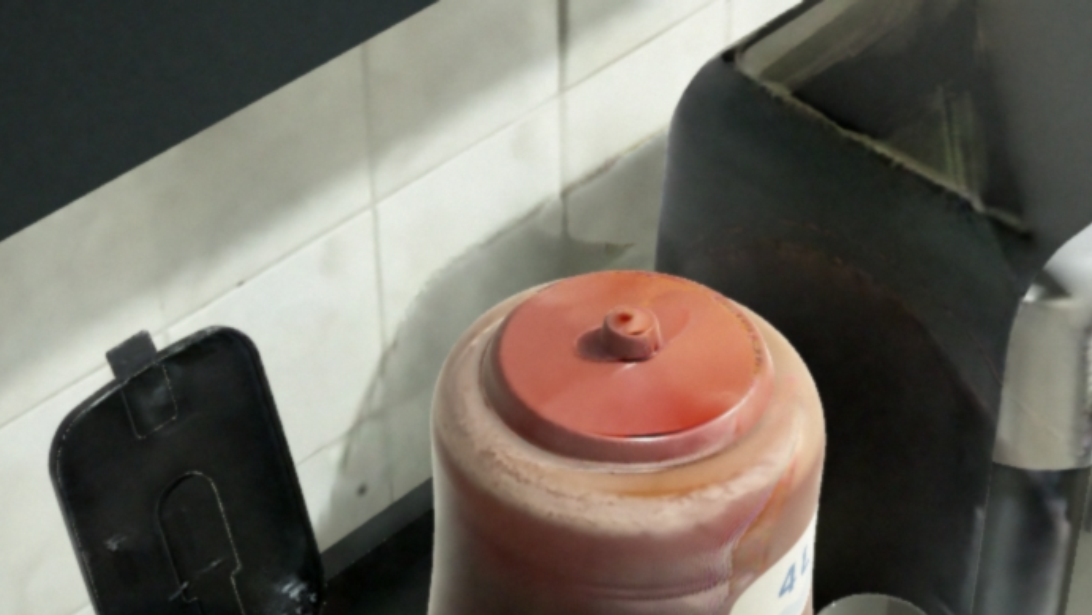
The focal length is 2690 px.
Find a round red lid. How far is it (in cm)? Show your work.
Pixel: (602, 359)
Endpoints: (481, 369), (774, 369)
Apparent size = 774 - 481 = 293 px
True size: about 14.2 cm
Distance from the camera = focal length * true size / apparent size = 2690 * 14.2 / 293 = 130.4 cm
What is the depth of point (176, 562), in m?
1.277
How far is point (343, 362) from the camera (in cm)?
164.5
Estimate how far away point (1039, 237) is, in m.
1.418
